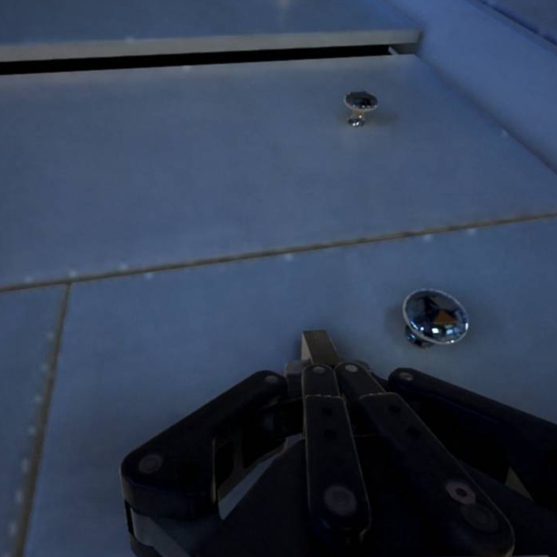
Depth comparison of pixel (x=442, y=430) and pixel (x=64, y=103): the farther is pixel (x=64, y=103).
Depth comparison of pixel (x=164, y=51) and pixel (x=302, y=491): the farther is pixel (x=164, y=51).
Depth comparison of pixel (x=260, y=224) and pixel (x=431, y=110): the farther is pixel (x=431, y=110).
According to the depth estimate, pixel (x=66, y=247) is 213 millimeters from the camera.
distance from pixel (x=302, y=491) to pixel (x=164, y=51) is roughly 457 millimeters
